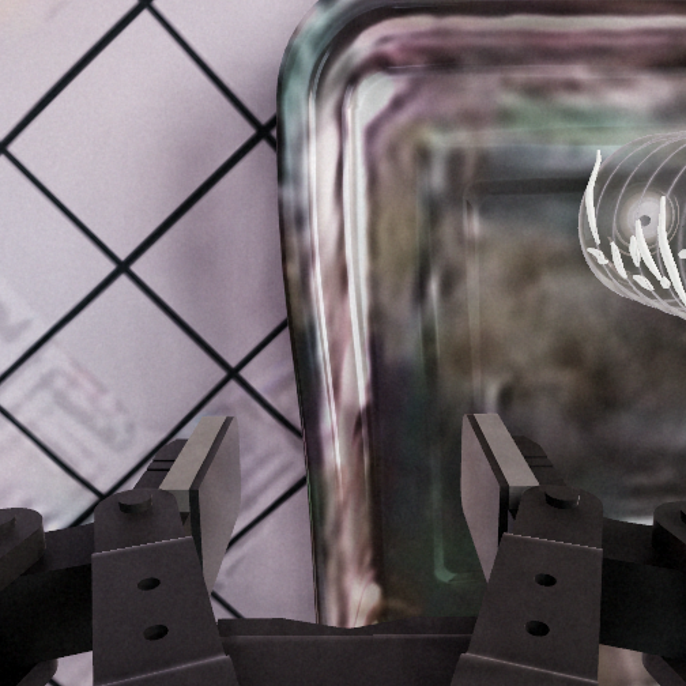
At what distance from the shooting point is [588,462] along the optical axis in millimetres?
199

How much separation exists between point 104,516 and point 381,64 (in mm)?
118

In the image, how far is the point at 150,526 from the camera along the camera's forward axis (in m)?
0.106

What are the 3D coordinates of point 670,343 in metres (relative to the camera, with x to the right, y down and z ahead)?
(0.088, 0.000, 0.193)

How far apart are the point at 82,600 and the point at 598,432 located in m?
0.140

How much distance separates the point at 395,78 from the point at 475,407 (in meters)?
0.086

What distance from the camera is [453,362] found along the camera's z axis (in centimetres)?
18.9

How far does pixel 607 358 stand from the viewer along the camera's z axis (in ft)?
0.632

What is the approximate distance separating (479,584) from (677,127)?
133 millimetres

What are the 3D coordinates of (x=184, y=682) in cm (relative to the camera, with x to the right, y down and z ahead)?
(-1.4, 2.9, 6.5)

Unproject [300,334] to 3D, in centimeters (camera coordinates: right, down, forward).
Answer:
(-1.0, -0.2, 16.5)

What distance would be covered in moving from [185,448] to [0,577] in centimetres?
4.2

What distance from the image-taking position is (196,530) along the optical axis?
4.78 inches

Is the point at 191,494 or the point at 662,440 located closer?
the point at 191,494

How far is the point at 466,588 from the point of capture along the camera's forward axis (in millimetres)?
205

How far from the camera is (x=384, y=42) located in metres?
0.163

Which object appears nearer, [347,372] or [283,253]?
[283,253]

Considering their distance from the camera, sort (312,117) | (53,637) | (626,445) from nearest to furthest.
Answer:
(53,637) → (312,117) → (626,445)

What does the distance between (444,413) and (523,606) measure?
0.114 meters

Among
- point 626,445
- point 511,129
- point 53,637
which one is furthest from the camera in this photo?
point 626,445

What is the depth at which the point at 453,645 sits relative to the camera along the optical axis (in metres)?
0.082

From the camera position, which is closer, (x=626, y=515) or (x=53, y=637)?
(x=53, y=637)

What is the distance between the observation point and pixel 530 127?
6.96 inches
